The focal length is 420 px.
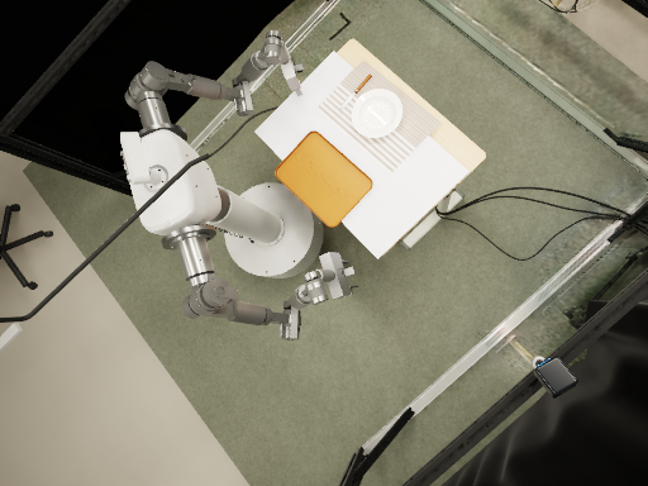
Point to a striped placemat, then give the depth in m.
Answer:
(391,155), 1.744 m

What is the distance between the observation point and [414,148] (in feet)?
5.65

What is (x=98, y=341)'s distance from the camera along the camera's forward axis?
2.75 m

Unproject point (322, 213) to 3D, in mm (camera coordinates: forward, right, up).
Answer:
(1780, -8, 125)

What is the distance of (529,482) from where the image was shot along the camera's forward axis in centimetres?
113.2

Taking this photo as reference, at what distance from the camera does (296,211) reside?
2.25 m

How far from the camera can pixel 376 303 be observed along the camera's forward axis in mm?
2358

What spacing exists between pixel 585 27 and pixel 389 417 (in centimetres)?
235.2

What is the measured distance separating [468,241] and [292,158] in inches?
42.47

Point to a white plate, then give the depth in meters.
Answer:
(370, 119), 1.776 meters

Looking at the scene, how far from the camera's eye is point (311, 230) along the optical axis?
7.260 feet

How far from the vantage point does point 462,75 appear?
241.0 cm

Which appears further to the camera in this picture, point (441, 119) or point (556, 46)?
point (556, 46)

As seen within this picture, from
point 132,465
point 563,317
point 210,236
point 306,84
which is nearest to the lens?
point 210,236

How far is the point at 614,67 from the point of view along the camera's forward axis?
2.23m

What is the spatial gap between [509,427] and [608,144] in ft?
4.94

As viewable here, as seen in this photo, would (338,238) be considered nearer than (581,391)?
No

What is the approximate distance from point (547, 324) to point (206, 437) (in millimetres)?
1990

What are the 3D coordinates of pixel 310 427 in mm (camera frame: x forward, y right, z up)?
(2355, -74, -1023)

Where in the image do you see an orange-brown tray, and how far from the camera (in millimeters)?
(337, 185), 1780 millimeters
